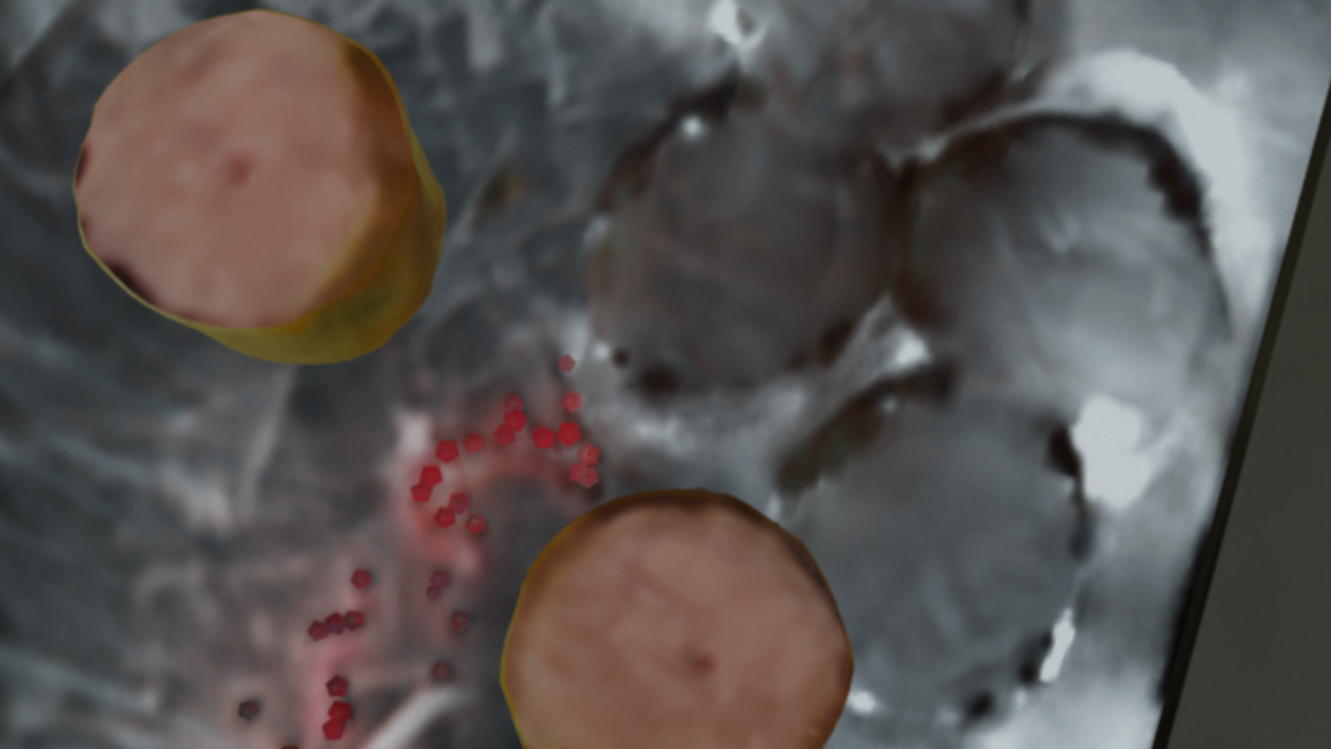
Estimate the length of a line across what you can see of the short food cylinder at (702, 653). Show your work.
True size ≈ 3.7 cm
Edge pixels: (514, 722), (837, 604)
Apparent size = √((837 − 514)² + (722 − 604)²) = 344 px
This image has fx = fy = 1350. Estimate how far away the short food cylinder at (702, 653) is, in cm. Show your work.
Depth = focal length × true size / apparent size = 1350 × 3.7 / 344 = 14.5 cm
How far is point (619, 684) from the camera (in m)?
0.146
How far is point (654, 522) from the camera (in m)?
0.148
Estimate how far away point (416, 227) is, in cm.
15.7
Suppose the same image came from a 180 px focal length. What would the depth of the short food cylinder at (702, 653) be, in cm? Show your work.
Depth = focal length × true size / apparent size = 180 × 3.7 / 344 = 1.9 cm
